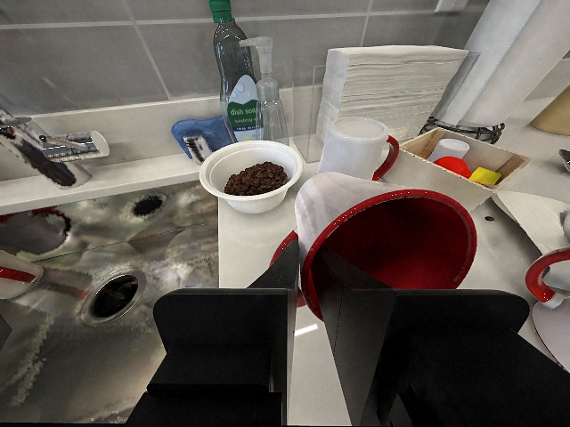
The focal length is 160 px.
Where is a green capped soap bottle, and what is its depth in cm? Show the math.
Pixel: (245, 106)
Edges: (221, 81), (255, 77)
Apparent size = √((255 - 221)² + (81 - 77)²) = 34 px
Real size ≈ 6.0 cm
Depth = focal length × real size / apparent size = 160 × 6.0 / 34 = 28.2 cm
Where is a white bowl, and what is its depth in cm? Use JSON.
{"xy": [232, 164], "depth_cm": 29.8}
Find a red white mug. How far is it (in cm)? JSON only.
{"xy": [356, 151], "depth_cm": 19.0}
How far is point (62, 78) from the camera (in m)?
0.27
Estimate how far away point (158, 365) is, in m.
0.28
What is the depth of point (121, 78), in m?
0.29
